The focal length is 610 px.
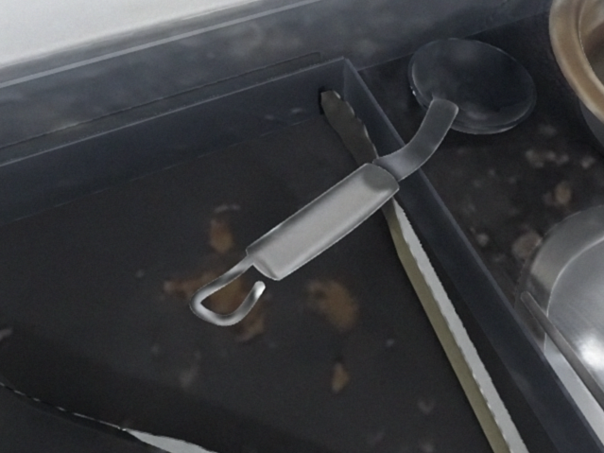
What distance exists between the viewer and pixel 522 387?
29.1cm

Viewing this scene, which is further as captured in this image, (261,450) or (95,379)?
(95,379)

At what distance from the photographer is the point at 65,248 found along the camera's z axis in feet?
1.162

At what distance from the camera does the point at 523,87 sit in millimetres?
410

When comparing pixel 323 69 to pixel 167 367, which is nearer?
pixel 167 367

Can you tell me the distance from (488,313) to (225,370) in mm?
134

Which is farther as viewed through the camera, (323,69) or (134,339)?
(323,69)

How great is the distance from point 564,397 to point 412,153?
0.470 ft

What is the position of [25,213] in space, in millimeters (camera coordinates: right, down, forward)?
(-146, -7, 364)

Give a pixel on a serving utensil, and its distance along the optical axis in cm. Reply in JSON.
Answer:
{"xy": [485, 79], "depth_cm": 42.8}

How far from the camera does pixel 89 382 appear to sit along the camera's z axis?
0.314 m

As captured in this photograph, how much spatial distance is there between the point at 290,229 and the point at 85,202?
15.2 centimetres

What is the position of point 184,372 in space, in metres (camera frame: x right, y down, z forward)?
(-0.055, 0.071, 0.313)

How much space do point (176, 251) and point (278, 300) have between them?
0.064 metres

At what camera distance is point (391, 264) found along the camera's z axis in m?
0.337

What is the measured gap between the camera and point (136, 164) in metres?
0.366

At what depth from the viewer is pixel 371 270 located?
336 millimetres

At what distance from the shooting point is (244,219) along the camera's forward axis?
0.358 meters
